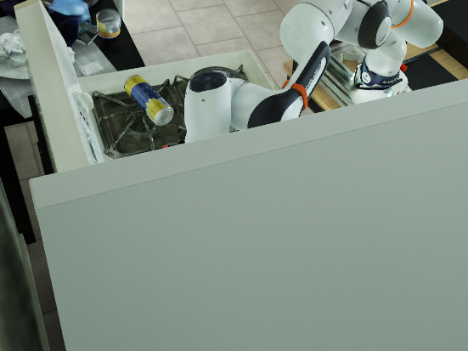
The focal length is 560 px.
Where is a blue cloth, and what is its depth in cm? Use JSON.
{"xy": [75, 7], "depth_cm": 190.4}
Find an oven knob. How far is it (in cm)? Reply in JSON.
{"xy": [85, 99], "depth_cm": 116.5}
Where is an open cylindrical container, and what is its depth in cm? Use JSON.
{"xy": [104, 21], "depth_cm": 189.5}
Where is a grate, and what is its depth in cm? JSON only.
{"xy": [118, 138], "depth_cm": 135.3}
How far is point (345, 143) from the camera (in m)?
0.646
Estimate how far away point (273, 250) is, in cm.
54.2
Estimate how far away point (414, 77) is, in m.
1.943
